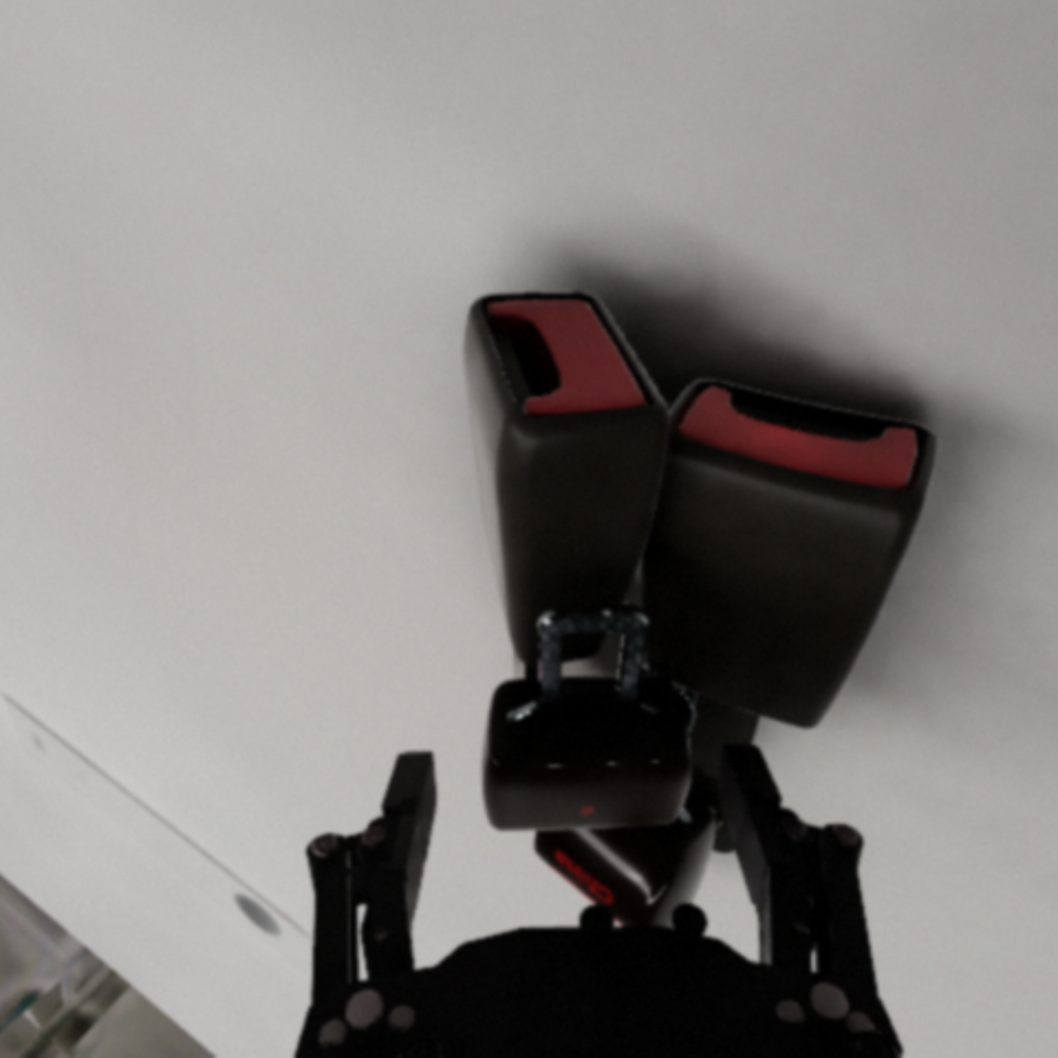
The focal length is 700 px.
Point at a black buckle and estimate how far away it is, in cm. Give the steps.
Location: (598, 735)
Edges: (485, 721), (683, 712)
Size in the image = sqrt((683 - 485)^2 + (721 - 712)^2) = 198 px
True size: about 4.7 cm
Distance = focal length * true size / size in the image = 700 * 4.7 / 198 = 16.6 cm
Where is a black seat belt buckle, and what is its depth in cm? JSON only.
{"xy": [532, 404], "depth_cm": 11.9}
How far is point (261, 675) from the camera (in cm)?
32.4
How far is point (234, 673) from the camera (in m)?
0.335
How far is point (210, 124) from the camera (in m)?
0.185
